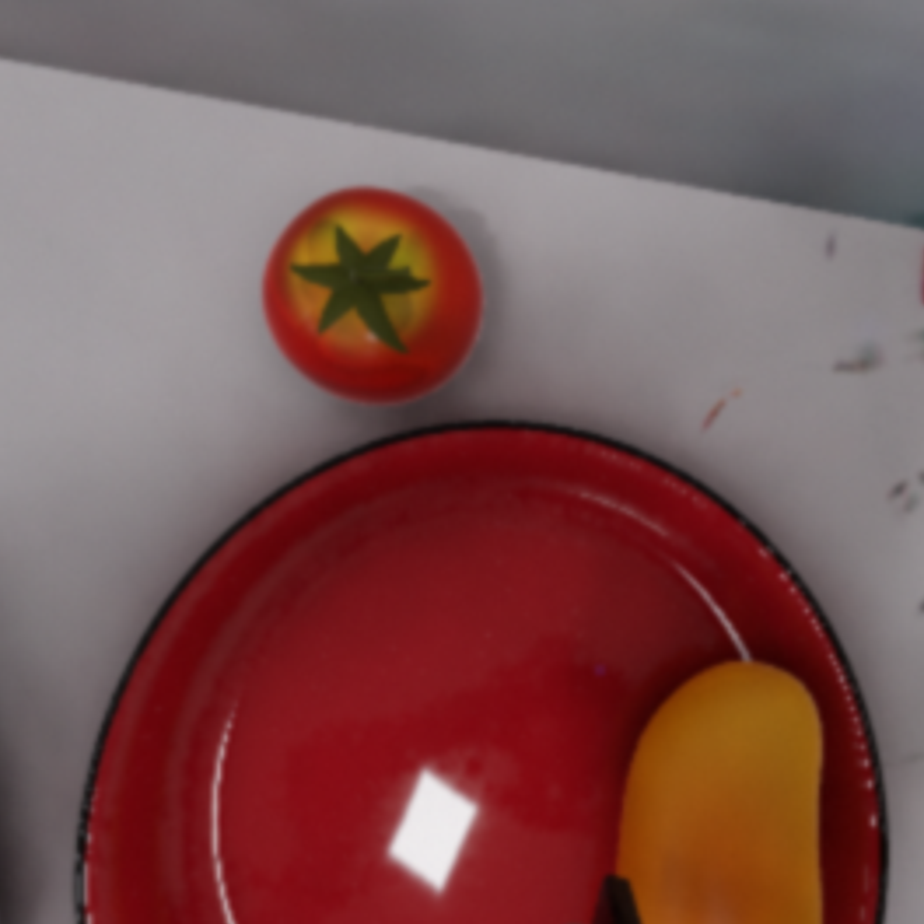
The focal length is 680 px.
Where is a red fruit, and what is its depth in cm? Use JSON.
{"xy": [348, 292], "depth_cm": 21.0}
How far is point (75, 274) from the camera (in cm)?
26.5
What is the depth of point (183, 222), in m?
0.270
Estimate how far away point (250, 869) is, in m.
0.226
